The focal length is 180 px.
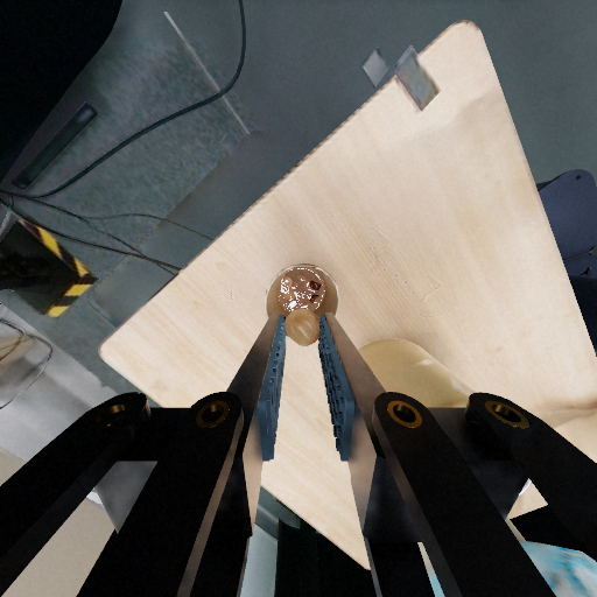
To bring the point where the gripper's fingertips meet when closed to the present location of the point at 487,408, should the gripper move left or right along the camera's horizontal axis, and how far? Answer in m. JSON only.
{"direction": "right", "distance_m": 0.037}

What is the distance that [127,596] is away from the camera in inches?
0.70

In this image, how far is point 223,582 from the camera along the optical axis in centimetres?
3.6

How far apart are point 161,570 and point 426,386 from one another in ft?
0.71

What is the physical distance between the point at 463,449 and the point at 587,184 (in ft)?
3.13

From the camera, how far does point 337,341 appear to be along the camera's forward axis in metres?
0.07

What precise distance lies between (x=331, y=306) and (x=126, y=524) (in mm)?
174

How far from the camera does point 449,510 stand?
2.3 cm

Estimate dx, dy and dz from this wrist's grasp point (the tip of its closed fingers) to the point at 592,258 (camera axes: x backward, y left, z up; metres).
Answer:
(-0.455, -0.894, 0.143)

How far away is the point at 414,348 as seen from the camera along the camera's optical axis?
0.810 ft

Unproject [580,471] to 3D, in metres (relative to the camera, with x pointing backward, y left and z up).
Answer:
(-0.027, -0.042, -0.026)

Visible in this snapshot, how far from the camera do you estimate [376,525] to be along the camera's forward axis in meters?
0.04

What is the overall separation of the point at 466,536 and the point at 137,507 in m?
0.04

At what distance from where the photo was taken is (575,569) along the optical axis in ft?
0.69

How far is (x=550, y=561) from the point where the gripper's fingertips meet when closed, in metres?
0.43

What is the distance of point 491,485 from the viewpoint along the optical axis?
0.113 ft

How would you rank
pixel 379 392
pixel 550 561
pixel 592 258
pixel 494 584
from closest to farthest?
pixel 494 584
pixel 379 392
pixel 550 561
pixel 592 258

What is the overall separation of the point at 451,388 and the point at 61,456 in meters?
0.23

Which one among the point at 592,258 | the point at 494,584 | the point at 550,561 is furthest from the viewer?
the point at 592,258

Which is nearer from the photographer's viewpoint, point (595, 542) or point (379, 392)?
point (595, 542)

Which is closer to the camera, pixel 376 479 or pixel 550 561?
pixel 376 479

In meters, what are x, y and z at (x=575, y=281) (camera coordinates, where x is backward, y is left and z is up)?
(-0.426, -0.642, 0.039)

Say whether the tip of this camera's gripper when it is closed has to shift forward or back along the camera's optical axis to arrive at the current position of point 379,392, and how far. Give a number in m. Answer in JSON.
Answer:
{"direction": "back", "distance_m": 0.055}

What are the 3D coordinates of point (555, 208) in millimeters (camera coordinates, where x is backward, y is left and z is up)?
(-519, -726, 255)

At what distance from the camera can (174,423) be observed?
0.129ft

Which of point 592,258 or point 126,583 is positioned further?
point 592,258

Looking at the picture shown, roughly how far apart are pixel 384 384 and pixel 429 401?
0.04 m
